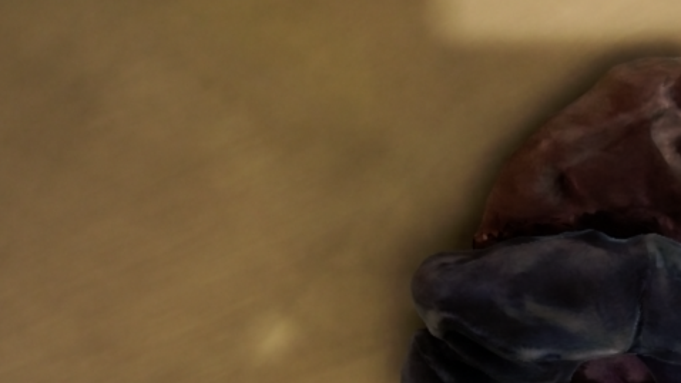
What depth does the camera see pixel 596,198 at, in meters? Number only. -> 0.17
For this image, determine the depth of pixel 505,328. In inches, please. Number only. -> 7
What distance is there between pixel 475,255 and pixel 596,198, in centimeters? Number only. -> 3
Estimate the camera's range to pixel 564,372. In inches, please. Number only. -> 8
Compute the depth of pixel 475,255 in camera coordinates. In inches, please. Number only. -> 7
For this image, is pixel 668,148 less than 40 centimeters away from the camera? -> yes
